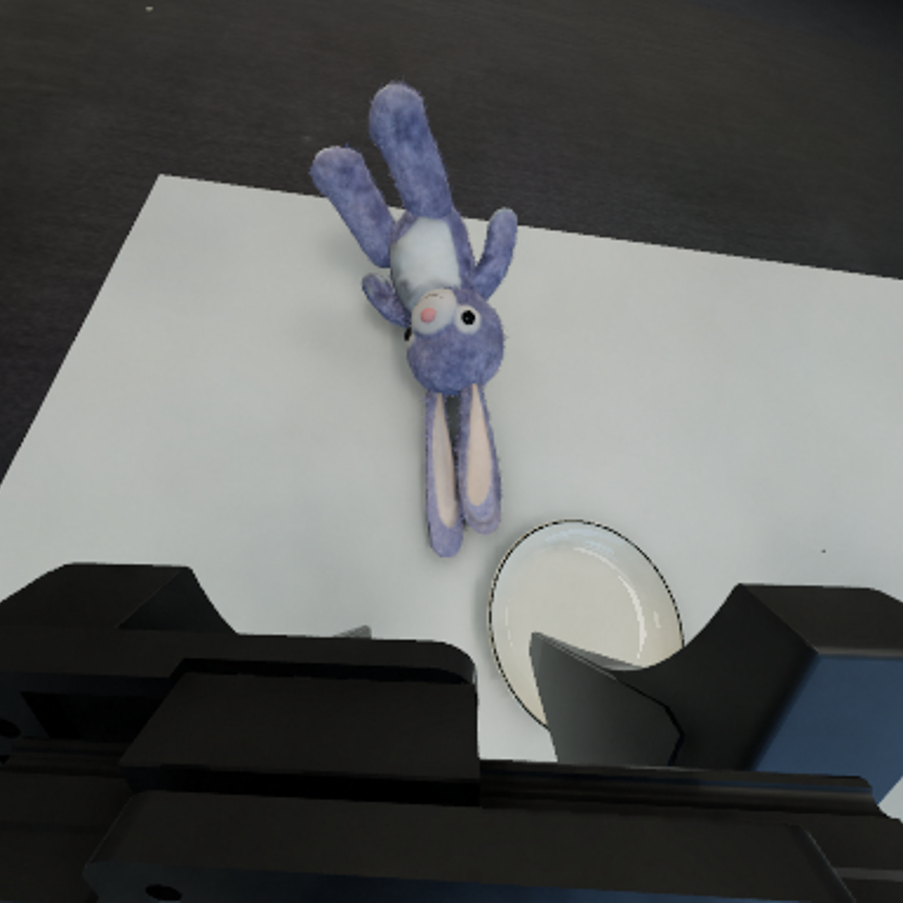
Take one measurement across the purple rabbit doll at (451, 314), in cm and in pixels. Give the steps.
Real size ≈ 35.7 cm
Opposite edges: (378, 92), (503, 471)
Size in the image = sqrt((503 - 378)^2 + (471 - 92)^2) = 399 px
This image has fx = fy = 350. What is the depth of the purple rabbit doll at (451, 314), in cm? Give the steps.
Distance = focal length * real size / size in the image = 350 * 35.7 / 399 = 31.3 cm
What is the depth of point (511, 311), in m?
0.48
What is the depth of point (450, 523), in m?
0.34
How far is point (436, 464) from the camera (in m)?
0.36
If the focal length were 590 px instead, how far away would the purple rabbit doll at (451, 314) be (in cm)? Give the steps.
Distance = focal length * real size / size in the image = 590 * 35.7 / 399 = 52.8 cm
